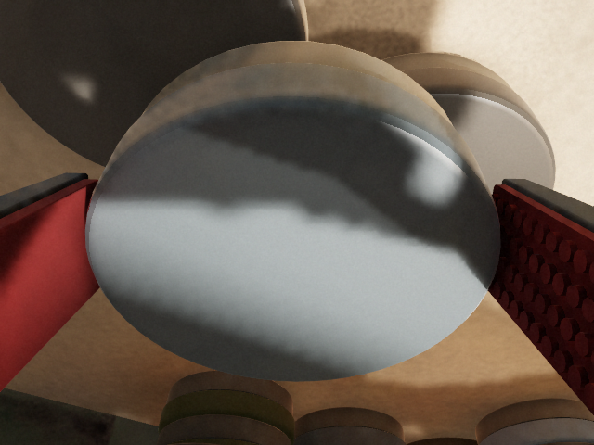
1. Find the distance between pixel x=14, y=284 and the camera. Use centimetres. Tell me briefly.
6.7 centimetres or so.
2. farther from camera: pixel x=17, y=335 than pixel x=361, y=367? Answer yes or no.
No.
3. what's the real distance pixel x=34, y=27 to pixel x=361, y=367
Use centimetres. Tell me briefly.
approx 11.0 centimetres
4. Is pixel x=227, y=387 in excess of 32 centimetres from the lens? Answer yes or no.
No.
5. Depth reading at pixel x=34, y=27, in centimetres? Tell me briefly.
10.9 centimetres.
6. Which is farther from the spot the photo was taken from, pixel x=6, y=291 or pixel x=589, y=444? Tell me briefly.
Pixel x=589, y=444 is more distant.
